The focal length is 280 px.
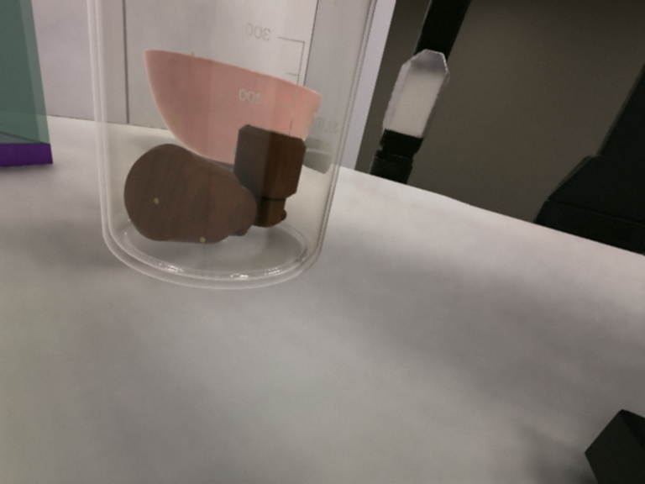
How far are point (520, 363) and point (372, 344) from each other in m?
0.04

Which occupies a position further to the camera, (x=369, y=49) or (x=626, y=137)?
(x=369, y=49)

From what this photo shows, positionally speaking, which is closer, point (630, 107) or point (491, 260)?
point (491, 260)

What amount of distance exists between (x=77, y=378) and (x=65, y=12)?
0.42 metres

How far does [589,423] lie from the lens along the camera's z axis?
0.07m

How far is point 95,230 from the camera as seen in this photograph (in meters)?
0.10

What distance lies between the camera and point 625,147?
1.407ft

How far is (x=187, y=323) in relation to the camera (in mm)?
67

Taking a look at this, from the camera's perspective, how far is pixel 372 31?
816mm

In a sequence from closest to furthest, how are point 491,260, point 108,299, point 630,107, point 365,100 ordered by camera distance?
point 108,299 → point 491,260 → point 630,107 → point 365,100

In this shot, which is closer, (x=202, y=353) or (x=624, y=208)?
(x=202, y=353)

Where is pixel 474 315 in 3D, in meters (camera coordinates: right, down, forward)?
(0.053, 0.026, 0.100)

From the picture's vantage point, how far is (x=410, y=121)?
0.49 m

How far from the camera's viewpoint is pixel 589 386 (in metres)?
0.08

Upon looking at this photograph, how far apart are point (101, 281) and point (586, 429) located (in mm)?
122

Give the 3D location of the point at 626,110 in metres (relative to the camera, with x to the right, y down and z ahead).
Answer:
(0.451, -0.195, 0.421)

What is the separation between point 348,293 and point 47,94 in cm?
40.7

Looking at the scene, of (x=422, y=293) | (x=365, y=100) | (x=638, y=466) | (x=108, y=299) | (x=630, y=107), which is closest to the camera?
(x=638, y=466)

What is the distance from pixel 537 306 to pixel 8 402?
0.517 feet

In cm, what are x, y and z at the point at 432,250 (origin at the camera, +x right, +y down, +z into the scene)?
(6.1, 0.5, 15.8)

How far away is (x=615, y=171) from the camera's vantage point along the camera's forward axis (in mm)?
439

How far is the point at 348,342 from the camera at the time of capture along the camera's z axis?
0.240 feet

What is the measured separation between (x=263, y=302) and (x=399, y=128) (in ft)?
1.62
